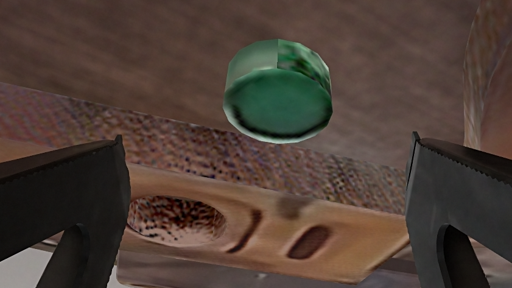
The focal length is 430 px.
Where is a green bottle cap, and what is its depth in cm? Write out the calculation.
Position in the image: (282, 89)
Edge pixels: (225, 83), (331, 99)
Span in pixels = √((331 - 225)² + (99 - 83)²) = 107 px
Physical span ≈ 2.7 cm
Distance from the camera = focal length · physical span / span in pixels = 430 · 2.7 / 107 = 10.9 cm
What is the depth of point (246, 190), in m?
0.126
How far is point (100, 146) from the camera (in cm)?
7.3
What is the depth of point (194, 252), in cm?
16.1
